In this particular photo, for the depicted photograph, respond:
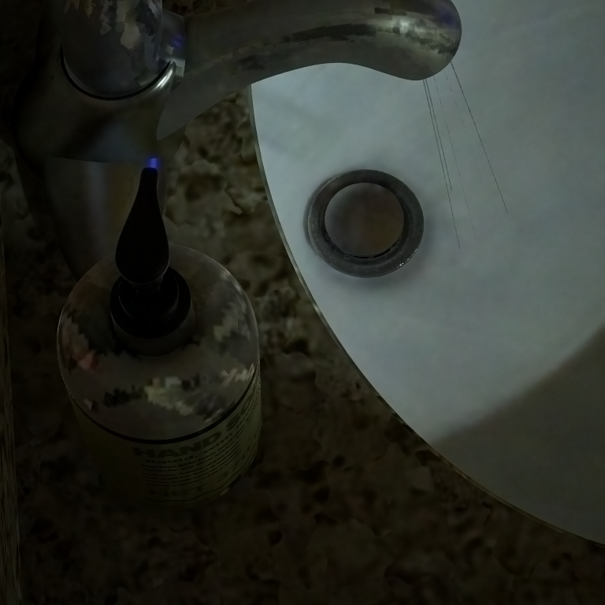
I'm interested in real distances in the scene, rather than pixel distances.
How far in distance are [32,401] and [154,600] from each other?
3.64 inches

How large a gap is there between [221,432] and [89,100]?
0.154m

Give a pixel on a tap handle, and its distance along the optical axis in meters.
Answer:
(116,57), 0.690 meters

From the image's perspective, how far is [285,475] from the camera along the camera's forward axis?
0.722 m

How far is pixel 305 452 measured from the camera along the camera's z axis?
72.6 centimetres

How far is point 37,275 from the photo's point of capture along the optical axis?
750mm

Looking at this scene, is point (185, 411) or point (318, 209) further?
point (318, 209)

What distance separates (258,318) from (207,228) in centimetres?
4.4

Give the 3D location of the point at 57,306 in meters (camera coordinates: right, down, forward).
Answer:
(-0.097, 0.001, 0.745)

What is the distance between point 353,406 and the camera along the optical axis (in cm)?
73.2

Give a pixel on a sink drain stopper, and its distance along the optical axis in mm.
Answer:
(375, 212), 916 mm

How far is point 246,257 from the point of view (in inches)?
29.66

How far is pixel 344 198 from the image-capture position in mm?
920

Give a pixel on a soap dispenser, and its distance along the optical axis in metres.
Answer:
(190,440), 0.626 metres

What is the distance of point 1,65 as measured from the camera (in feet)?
2.566

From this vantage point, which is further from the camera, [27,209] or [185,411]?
[27,209]

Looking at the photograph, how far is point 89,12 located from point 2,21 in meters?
0.121

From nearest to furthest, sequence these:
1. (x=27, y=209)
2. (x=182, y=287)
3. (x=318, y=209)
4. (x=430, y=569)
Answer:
(x=182, y=287) < (x=430, y=569) < (x=27, y=209) < (x=318, y=209)

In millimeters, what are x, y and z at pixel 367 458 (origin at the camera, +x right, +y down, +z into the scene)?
(25, 60, 725)

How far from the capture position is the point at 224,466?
0.678 m
